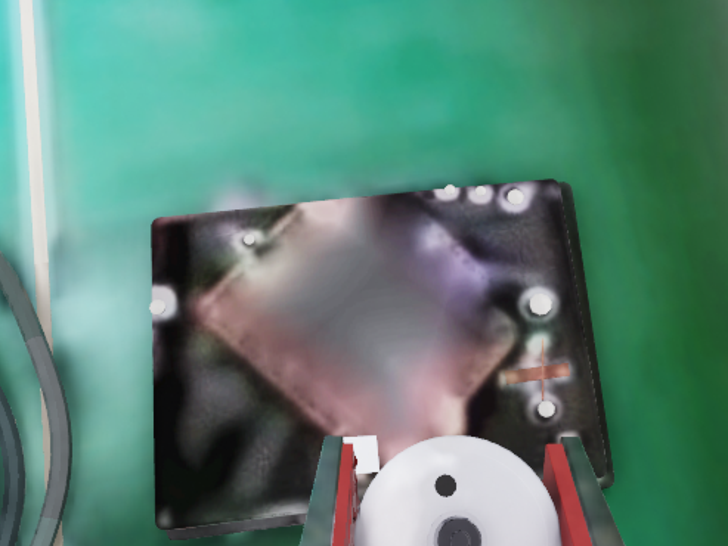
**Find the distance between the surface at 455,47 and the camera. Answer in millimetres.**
303 millimetres

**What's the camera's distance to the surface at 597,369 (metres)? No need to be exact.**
0.26 metres

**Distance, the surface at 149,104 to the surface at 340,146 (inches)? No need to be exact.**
3 inches

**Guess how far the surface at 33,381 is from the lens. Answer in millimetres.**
274 millimetres

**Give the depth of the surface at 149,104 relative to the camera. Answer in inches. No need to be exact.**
12 inches

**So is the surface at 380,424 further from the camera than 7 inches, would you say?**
yes

